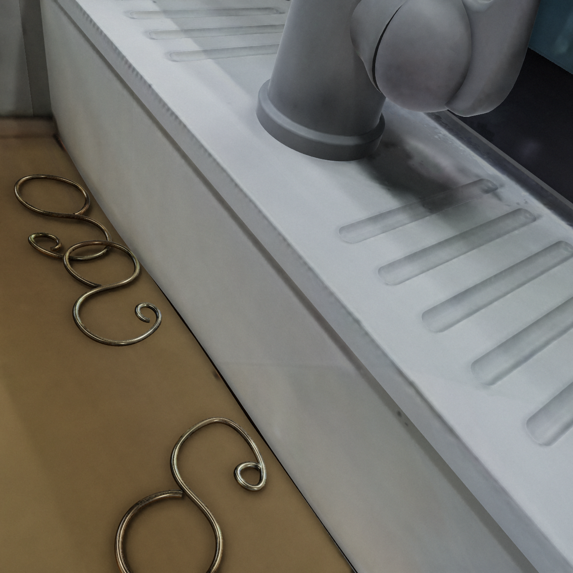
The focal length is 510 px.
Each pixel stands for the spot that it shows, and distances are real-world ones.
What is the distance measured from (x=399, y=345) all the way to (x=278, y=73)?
0.103m

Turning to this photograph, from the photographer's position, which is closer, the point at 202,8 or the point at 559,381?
the point at 559,381

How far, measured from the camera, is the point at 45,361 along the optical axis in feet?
0.665

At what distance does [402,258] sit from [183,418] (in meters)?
0.110

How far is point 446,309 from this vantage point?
14.7cm

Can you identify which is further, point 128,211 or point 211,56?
point 128,211

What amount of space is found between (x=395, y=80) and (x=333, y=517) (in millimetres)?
147

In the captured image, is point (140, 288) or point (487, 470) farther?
point (140, 288)

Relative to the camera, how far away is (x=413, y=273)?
0.154 meters

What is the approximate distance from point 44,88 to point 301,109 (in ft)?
0.643

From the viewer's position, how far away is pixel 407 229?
0.164 meters

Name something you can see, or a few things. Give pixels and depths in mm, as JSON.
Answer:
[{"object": "metal hook", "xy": [214, 420], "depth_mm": 208}]

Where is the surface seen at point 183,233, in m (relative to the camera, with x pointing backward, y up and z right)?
(-0.211, 0.022, -0.042)

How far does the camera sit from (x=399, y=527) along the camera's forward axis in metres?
0.154

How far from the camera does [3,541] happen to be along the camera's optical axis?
0.157 meters

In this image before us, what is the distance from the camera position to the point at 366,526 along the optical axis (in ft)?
0.554

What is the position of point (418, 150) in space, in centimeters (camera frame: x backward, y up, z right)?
(-20.0, 5.3, 5.2)

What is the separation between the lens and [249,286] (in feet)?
0.593
